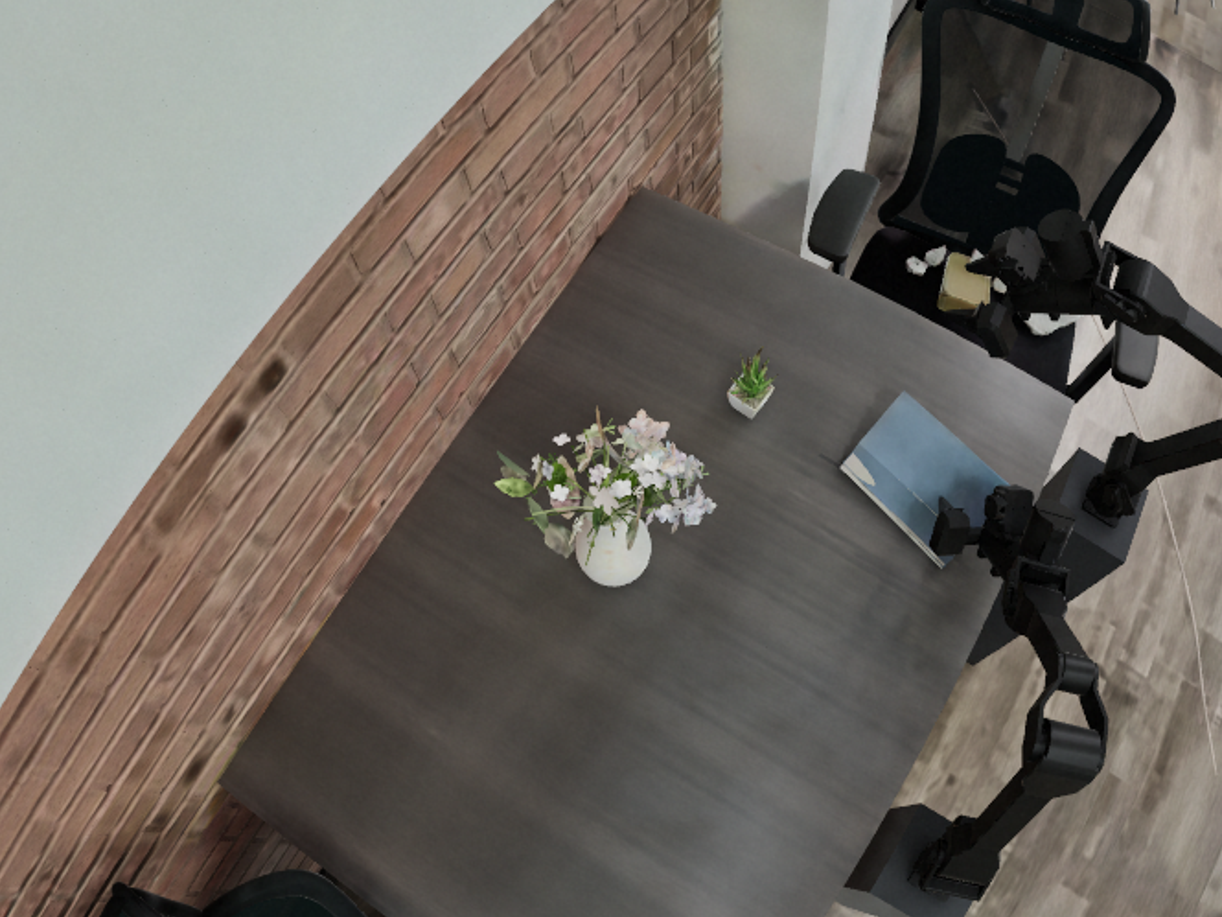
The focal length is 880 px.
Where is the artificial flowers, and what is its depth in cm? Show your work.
Pixel: (514, 481)
Opposite edges: (524, 520), (680, 451)
Span in pixels = √((680 − 524)² + (520 − 451)²) = 171 px
True span ≈ 20.3 cm
Depth = focal length × true span / span in pixels = 880 × 20.3 / 171 = 104.5 cm
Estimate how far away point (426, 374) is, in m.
1.20
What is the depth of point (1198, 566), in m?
1.75
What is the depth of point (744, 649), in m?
1.18
